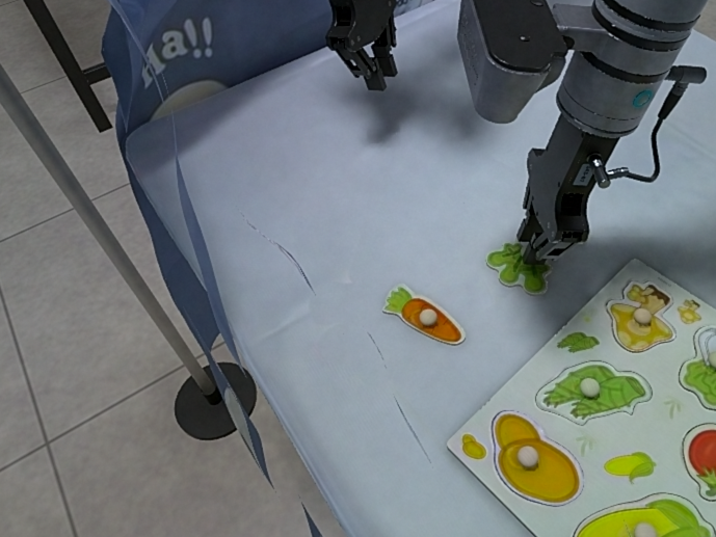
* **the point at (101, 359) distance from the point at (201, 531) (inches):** 17.5
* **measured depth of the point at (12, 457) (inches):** 51.5
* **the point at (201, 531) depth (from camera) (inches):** 46.2
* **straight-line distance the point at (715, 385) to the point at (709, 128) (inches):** 11.3
